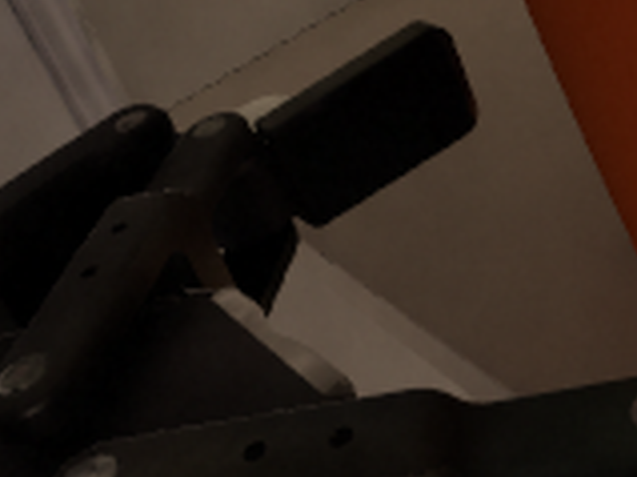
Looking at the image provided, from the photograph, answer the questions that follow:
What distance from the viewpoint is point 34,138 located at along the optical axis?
0.514m

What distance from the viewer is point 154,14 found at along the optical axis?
12.71 inches

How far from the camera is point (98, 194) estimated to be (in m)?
0.204

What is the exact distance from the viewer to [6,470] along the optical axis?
0.459 feet

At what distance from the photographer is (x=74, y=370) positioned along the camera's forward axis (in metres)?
0.142

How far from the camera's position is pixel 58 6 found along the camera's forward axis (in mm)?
484
